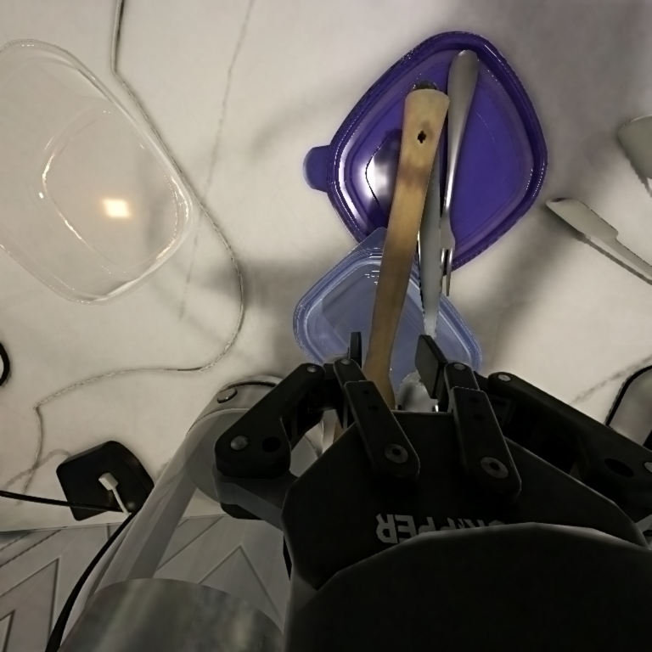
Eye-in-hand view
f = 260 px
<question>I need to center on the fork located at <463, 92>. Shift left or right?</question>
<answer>right</answer>
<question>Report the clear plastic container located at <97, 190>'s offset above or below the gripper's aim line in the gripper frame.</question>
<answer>103 millimetres up</answer>
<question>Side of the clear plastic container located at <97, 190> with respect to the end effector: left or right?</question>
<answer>left</answer>
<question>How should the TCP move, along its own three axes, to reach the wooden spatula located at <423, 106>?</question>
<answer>17 millimetres to the right, then 137 millimetres up, then 40 millimetres forward</answer>
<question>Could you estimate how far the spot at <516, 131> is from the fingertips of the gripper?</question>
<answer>223 millimetres</answer>
